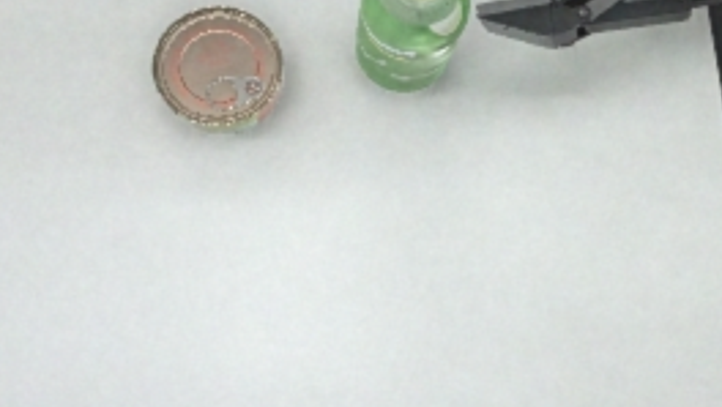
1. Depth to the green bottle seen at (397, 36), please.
Along the camera's viewing axis, the green bottle seen at (397, 36) is 45.4 centimeters out.
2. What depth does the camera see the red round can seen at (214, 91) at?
The camera sees the red round can seen at (214, 91) at a depth of 53.1 centimeters.
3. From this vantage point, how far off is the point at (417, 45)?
From the lens, the point at (417, 45) is about 45.9 centimeters away.
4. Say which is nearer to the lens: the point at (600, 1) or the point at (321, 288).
Of the point at (600, 1) and the point at (321, 288), nearest the camera position is the point at (600, 1).
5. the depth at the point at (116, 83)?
The distance from the camera to the point at (116, 83) is 55.8 centimeters.
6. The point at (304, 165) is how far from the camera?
Measured from the camera, the point at (304, 165) is 55.6 centimeters away.
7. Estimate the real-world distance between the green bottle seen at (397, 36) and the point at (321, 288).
The direct distance between the green bottle seen at (397, 36) and the point at (321, 288) works out to 17.5 centimeters.
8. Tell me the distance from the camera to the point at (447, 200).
Seen from the camera, the point at (447, 200) lies at a depth of 55.7 centimeters.
